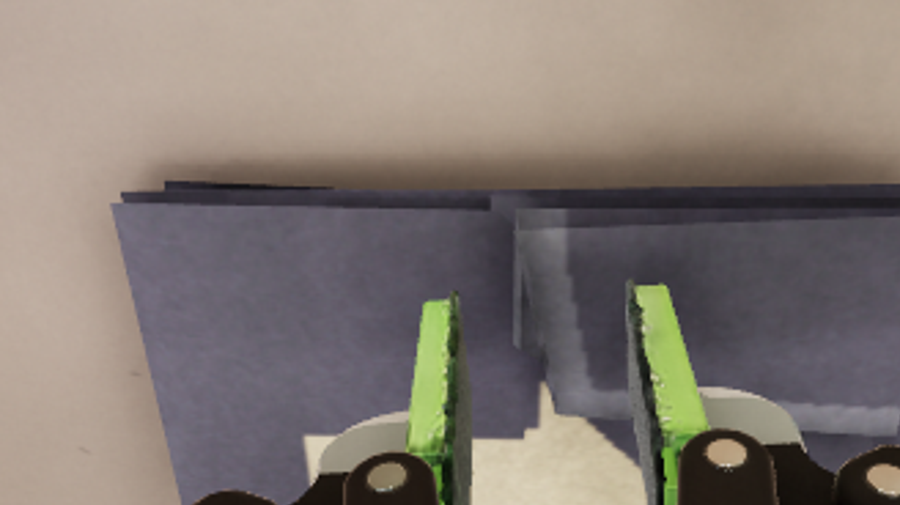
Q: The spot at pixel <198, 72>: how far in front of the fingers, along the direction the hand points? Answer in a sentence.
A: The along-axis distance from the fingertips to the spot at pixel <198, 72> works out to 1.3 inches.
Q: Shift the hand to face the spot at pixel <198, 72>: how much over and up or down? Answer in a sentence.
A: For a straight-on approach to the spot at pixel <198, 72>, shift the end effector 2.5 inches left and 1.4 inches up.
